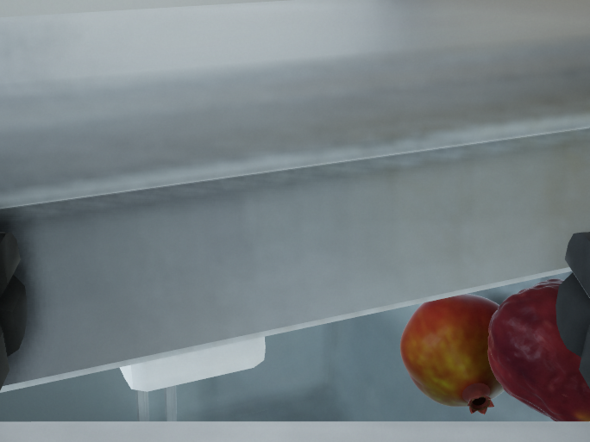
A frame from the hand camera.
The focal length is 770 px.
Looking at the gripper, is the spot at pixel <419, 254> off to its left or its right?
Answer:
right
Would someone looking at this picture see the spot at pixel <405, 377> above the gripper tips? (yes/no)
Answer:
no
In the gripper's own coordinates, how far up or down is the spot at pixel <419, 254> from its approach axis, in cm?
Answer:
down by 1.5 cm
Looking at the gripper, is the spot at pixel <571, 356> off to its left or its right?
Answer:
right
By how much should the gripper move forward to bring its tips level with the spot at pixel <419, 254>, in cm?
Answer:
2.9 cm
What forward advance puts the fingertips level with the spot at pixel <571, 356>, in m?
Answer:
0.207 m
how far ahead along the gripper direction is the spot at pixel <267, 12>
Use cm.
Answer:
12.9 cm
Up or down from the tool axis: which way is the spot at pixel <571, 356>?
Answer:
down
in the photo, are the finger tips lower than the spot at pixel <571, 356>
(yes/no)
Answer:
no
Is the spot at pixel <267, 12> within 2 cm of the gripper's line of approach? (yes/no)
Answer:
yes
